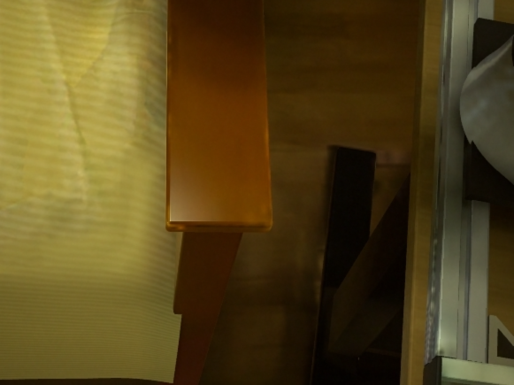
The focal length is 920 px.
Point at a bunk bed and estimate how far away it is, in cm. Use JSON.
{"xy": [222, 29], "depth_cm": 61.4}
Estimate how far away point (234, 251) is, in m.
0.653
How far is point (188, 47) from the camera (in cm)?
60.6
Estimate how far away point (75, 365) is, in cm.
90.9
